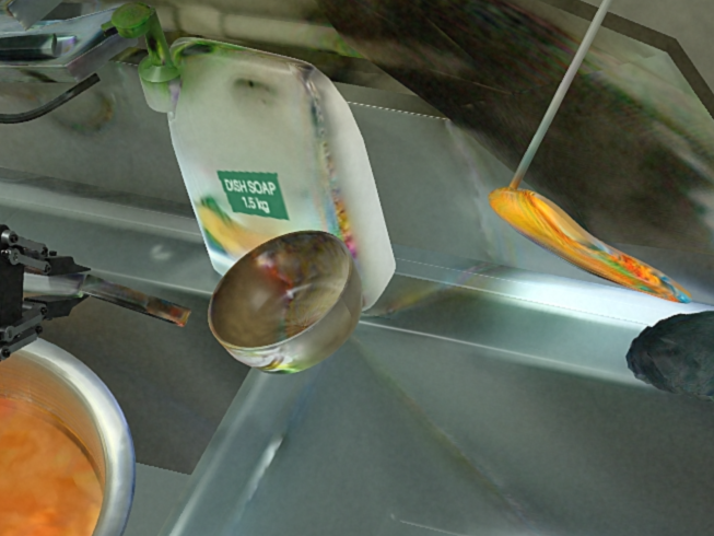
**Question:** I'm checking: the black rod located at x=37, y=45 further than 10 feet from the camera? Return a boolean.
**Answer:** false

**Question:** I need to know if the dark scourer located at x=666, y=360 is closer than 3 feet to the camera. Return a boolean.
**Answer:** false

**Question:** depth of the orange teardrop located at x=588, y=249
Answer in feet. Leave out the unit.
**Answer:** 5.3

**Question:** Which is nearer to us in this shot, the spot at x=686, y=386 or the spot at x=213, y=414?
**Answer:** spot at x=686, y=386

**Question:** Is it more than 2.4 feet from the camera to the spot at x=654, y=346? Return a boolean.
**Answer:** true

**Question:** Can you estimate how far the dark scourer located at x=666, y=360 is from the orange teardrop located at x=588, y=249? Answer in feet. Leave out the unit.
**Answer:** 0.6

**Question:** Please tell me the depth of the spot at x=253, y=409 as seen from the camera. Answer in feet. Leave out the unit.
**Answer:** 6.0

